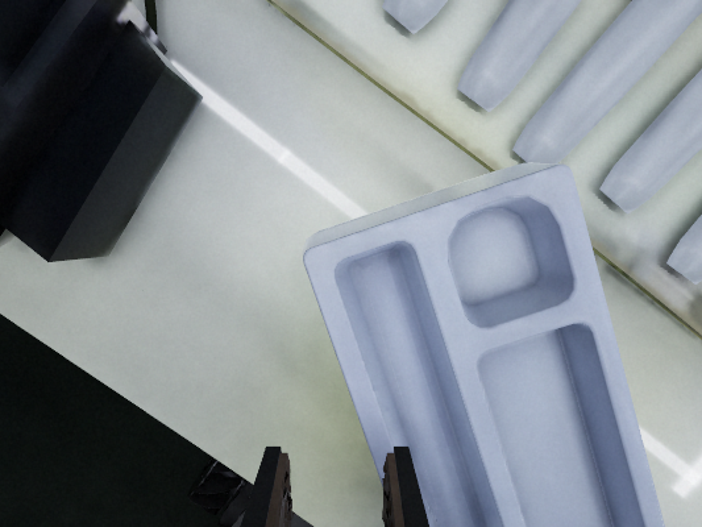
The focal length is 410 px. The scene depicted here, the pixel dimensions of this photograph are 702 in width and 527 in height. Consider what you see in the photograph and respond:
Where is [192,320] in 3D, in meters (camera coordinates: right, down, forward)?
(-0.125, 0.045, 0.324)

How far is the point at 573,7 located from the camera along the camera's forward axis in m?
0.265

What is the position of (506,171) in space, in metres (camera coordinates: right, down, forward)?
(0.057, -0.033, 0.151)

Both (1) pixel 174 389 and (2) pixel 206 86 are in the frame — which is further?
(1) pixel 174 389

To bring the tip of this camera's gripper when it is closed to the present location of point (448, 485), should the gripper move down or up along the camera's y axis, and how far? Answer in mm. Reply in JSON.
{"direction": "down", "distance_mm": 30}

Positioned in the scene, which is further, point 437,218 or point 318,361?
point 318,361

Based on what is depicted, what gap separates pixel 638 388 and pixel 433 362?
0.275 meters

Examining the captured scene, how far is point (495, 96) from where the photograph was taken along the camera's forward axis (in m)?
0.276

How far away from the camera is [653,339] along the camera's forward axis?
0.333 meters

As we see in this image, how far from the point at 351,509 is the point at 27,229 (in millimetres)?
316

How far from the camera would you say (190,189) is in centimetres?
31.3

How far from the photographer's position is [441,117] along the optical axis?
0.978 feet

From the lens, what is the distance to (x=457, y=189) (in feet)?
0.492

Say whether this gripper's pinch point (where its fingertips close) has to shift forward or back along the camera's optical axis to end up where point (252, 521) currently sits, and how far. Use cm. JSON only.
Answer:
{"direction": "back", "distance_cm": 2.5}

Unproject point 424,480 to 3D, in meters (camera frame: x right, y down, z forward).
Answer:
(0.031, 0.090, 0.171)

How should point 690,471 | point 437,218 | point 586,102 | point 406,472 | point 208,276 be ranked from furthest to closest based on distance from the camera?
1. point 690,471
2. point 208,276
3. point 586,102
4. point 437,218
5. point 406,472

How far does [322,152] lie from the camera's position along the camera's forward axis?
311mm

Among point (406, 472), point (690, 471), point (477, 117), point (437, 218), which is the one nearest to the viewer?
point (406, 472)

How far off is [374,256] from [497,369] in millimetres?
68

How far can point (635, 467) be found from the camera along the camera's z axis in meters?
0.145

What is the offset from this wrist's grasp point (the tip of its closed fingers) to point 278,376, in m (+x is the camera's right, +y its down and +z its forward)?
(-0.055, 0.028, 0.214)

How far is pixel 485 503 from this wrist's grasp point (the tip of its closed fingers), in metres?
0.079

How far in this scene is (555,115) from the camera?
273 mm

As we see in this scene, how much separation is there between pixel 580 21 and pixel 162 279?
13.91 inches

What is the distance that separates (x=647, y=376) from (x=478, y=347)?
287 millimetres

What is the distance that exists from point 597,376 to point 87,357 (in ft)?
1.144
